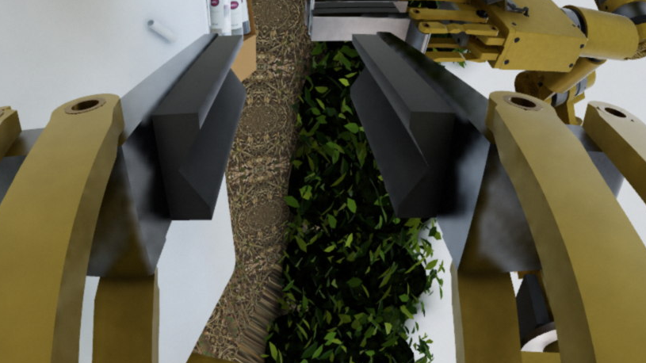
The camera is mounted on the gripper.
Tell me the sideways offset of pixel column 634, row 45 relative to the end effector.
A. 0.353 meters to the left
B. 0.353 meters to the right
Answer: B.
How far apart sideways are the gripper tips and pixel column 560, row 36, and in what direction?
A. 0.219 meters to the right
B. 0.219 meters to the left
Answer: A.
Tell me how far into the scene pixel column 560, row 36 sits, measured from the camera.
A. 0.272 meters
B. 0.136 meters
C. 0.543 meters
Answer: A.
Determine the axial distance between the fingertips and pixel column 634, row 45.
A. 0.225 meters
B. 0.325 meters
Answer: A.
